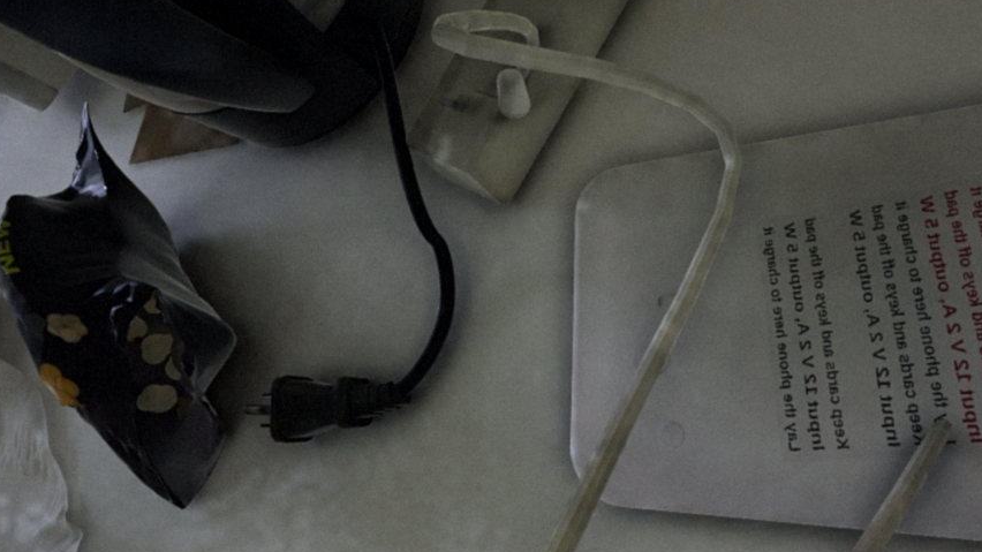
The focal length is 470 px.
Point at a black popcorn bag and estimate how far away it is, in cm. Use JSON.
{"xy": [76, 309], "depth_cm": 17.4}
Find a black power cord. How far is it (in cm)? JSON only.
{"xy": [352, 409], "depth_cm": 18.1}
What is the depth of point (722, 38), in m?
0.175
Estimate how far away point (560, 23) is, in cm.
16.7
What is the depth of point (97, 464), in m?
0.252
